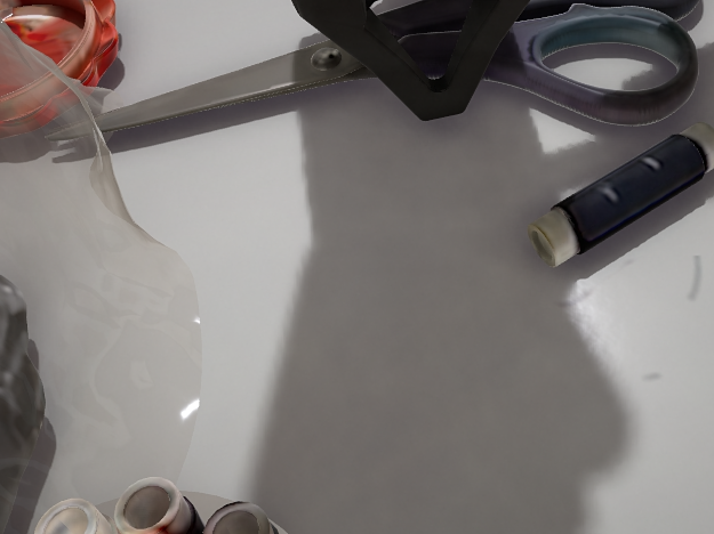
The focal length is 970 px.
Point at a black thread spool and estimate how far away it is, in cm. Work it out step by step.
Position in the image: (636, 200)
Opposite edges: (613, 169), (642, 216)
Apparent size = √((642 − 613)² + (216 − 169)²) = 55 px
True size ≈ 1.5 cm
Distance = focal length × true size / apparent size = 970 × 1.5 / 55 = 26.5 cm
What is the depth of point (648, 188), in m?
0.266
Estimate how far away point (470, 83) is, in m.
0.290
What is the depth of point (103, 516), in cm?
19.1
